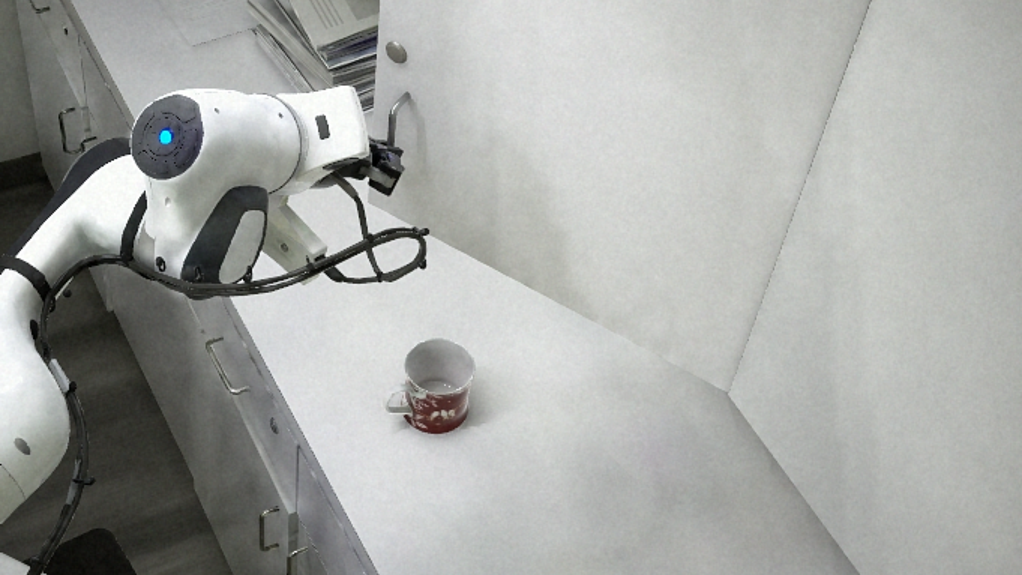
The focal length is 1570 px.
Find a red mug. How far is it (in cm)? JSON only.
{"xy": [432, 373], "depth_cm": 213.5}
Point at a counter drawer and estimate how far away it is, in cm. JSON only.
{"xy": [264, 410], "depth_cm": 221.8}
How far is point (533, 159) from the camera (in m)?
1.53
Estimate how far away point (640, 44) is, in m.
1.36
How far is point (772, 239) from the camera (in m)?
1.43
